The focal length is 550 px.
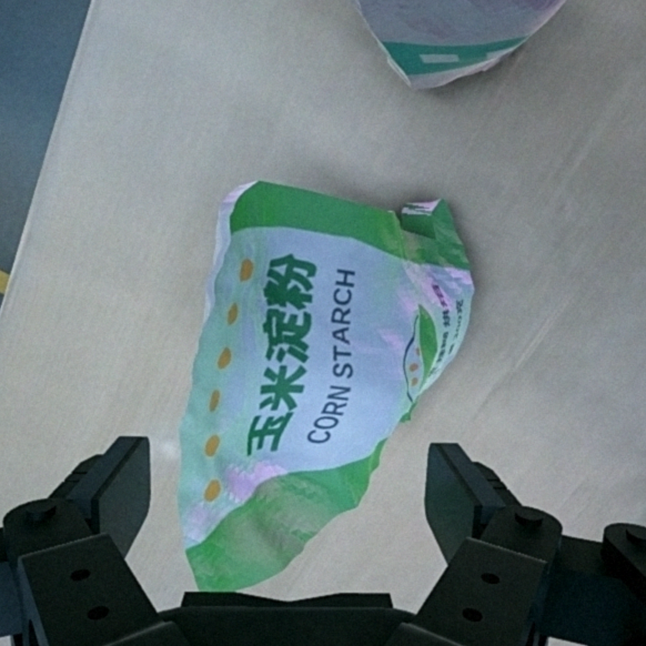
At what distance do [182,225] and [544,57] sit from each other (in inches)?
8.45

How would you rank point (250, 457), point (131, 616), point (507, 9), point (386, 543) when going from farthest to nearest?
point (386, 543), point (250, 457), point (507, 9), point (131, 616)

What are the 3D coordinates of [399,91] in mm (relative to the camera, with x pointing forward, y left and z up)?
(295, -40, 122)

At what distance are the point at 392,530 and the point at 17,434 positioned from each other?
27.0 centimetres

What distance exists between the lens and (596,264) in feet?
1.073

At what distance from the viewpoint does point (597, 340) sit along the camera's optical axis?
34.4cm

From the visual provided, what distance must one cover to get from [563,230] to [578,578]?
0.261 metres

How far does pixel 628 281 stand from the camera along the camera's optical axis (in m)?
0.330

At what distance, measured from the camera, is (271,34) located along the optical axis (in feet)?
0.938

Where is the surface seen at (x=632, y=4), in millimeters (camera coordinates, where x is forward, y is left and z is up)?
(279, -154, 159)

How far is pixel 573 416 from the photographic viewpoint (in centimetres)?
36.4

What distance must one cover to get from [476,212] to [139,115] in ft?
0.637

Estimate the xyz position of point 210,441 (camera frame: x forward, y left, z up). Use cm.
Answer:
(20.9, 4.3, -4.5)

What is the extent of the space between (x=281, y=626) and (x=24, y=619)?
0.037 metres

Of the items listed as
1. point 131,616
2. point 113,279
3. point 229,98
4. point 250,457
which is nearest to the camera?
point 131,616

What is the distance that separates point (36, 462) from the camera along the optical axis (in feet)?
1.254

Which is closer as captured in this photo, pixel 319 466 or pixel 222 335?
pixel 222 335

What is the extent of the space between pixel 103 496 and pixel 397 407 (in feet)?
0.552

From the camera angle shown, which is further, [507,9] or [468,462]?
[507,9]

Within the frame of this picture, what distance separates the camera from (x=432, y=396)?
0.360 m

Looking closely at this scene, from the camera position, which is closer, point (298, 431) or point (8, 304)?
point (298, 431)

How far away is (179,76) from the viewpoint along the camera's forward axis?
0.962 ft

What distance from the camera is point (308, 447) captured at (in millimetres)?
252
